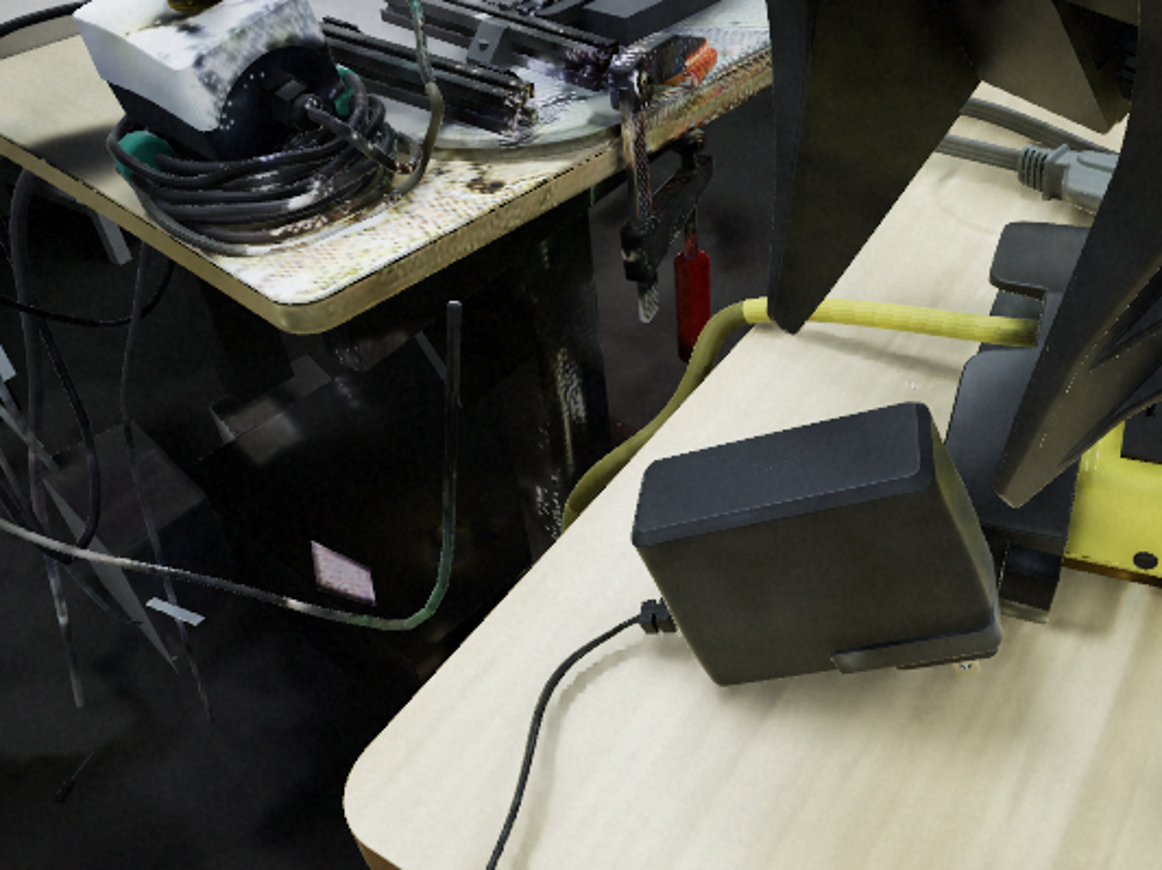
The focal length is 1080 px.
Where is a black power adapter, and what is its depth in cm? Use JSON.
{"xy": [836, 589], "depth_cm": 25.8}
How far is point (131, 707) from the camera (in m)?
1.329
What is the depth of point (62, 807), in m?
1.228
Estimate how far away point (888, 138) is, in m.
0.260
